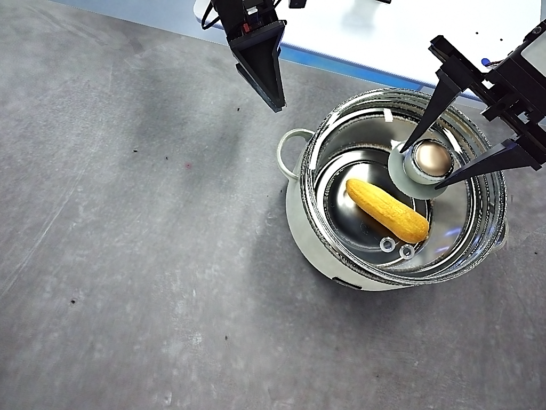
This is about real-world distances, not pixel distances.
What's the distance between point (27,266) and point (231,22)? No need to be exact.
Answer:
44cm
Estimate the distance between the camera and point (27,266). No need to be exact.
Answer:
45cm
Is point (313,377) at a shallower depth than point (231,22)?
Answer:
no
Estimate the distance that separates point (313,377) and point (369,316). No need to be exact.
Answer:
12cm
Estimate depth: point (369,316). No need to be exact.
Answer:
47cm
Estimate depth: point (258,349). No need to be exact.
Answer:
45cm
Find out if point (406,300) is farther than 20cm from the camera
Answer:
yes
